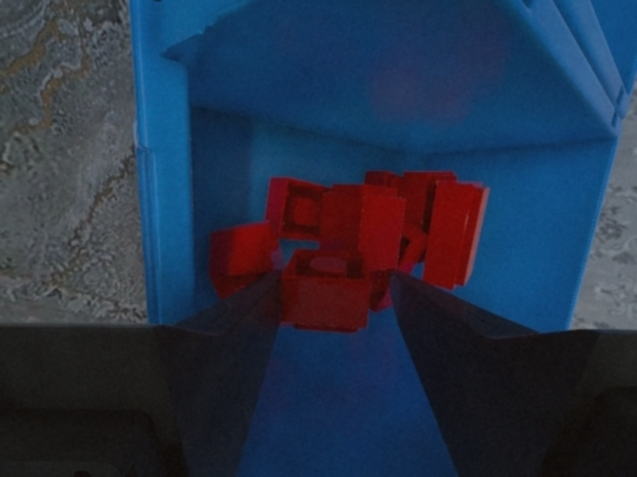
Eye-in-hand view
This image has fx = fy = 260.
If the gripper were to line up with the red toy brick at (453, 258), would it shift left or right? right
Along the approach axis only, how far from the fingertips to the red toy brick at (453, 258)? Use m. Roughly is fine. 0.04
